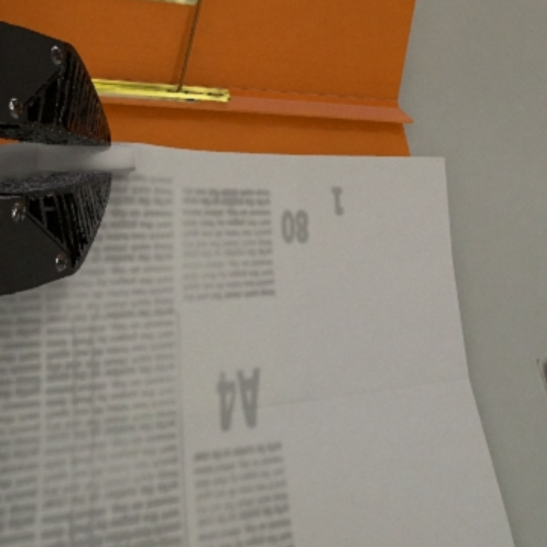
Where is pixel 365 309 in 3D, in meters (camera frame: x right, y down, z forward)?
(0.041, 0.014, 0.237)

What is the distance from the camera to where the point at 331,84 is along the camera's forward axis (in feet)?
0.936

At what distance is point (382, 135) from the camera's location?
0.943 ft

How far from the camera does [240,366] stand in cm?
21.9

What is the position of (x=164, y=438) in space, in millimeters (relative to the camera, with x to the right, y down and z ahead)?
(-40, 60, 210)

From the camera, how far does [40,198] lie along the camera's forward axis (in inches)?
5.37

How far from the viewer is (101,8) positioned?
0.241 meters

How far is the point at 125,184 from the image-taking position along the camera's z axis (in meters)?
0.200

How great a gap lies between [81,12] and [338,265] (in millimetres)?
172

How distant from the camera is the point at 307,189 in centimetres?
23.0

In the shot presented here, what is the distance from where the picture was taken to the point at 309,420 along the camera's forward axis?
224 millimetres

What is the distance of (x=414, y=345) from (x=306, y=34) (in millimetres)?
168

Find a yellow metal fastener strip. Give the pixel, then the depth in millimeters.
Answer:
[157,90], 250 millimeters
